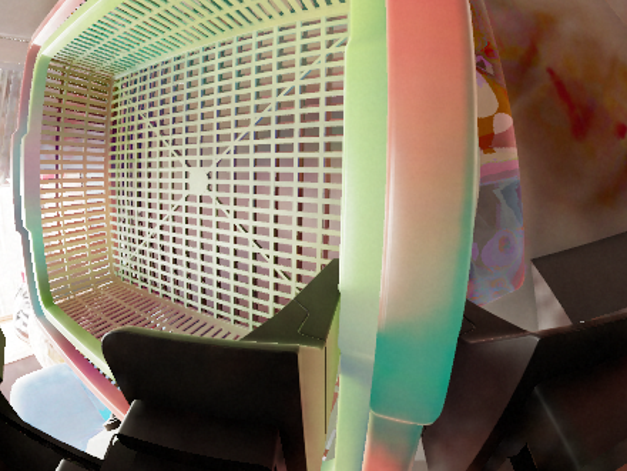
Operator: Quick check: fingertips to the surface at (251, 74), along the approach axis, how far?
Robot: ~102 mm
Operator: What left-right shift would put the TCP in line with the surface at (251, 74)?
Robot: left 59 mm
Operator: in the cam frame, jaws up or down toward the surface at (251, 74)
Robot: up
